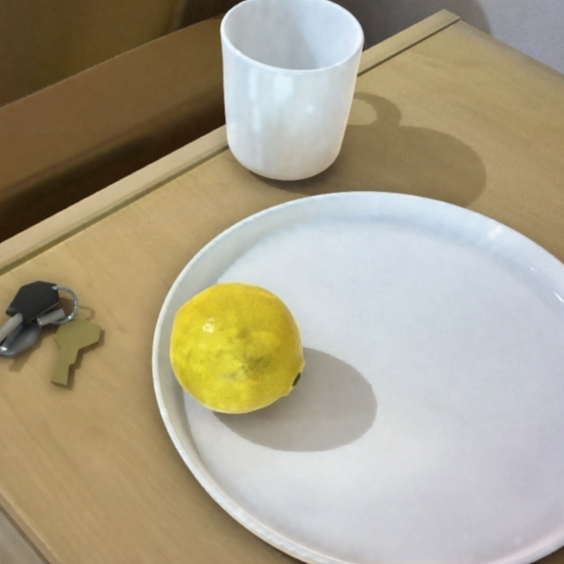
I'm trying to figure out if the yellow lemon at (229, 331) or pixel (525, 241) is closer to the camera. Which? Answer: The yellow lemon at (229, 331)
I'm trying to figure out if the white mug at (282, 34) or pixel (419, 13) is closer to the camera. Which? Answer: The white mug at (282, 34)
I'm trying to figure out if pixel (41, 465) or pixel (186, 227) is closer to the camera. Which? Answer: Pixel (41, 465)
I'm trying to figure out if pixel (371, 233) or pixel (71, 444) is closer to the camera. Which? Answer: Pixel (71, 444)
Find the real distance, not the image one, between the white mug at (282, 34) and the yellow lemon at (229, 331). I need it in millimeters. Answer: 265 mm
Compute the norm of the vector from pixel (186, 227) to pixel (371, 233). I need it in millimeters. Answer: 120 mm
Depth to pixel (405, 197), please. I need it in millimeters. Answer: 579 mm
